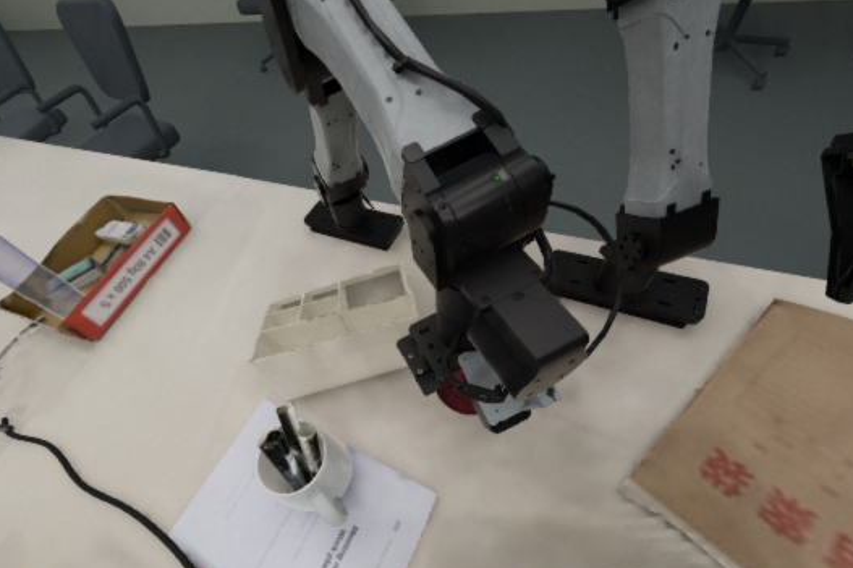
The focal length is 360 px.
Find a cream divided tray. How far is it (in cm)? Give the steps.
Position in the image: (309, 348)
Edges: (249, 362), (417, 310)
Span in pixels = √((417 − 249)² + (362 − 310)²) = 176 px
Actual span ≈ 24.1 cm
Depth = focal length × actual span ÷ span in pixels = 360 × 24.1 ÷ 176 = 49.3 cm
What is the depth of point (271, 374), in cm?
48.4
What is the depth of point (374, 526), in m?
0.43
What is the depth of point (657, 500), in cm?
39.0
